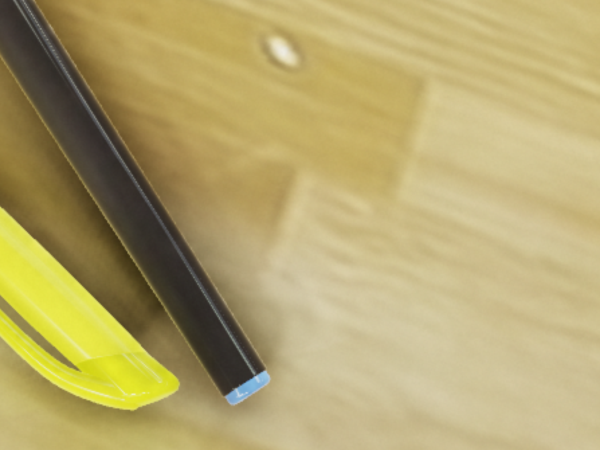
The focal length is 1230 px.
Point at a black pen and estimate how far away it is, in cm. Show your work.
Location: (118, 204)
Edge pixels: (102, 211), (148, 181)
Size in the image = √((148 - 102)² + (211 - 181)²) = 55 px
Physical size ≈ 1.0 cm
Depth = focal length × physical size / size in the image = 1230 × 1.0 / 55 = 22.4 cm
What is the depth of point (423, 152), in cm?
24.3
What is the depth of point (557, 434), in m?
0.234
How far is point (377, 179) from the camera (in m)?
0.241
